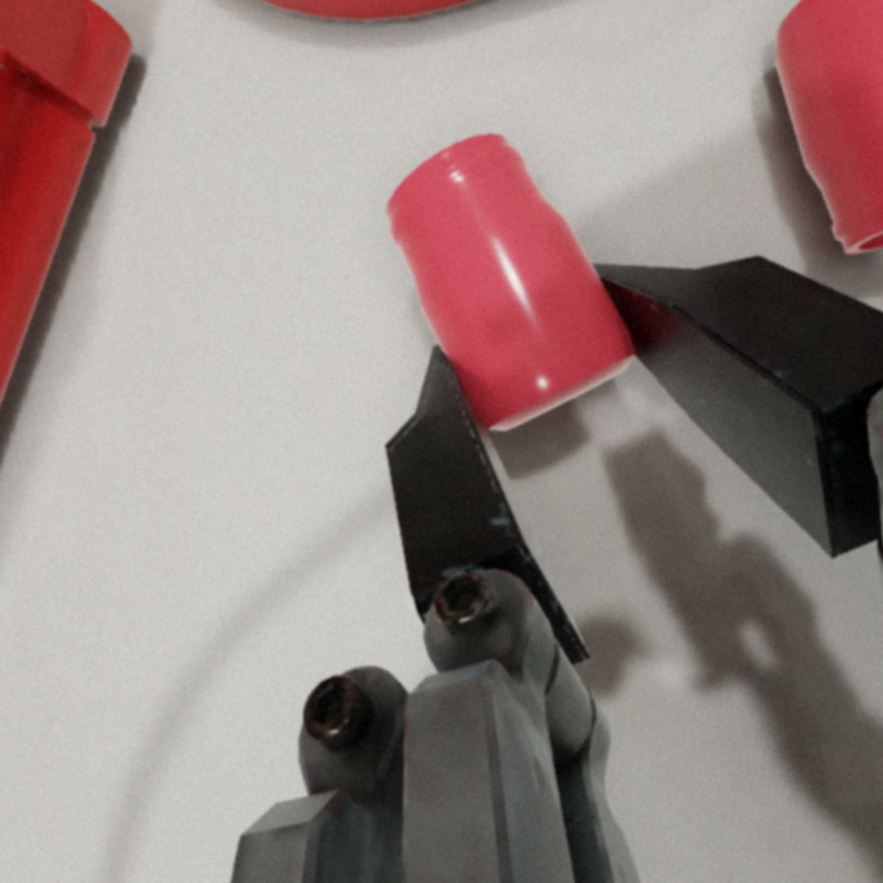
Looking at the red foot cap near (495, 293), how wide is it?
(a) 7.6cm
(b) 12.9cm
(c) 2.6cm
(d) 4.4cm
c
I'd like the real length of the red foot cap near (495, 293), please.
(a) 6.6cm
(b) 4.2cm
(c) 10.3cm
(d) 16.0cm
b
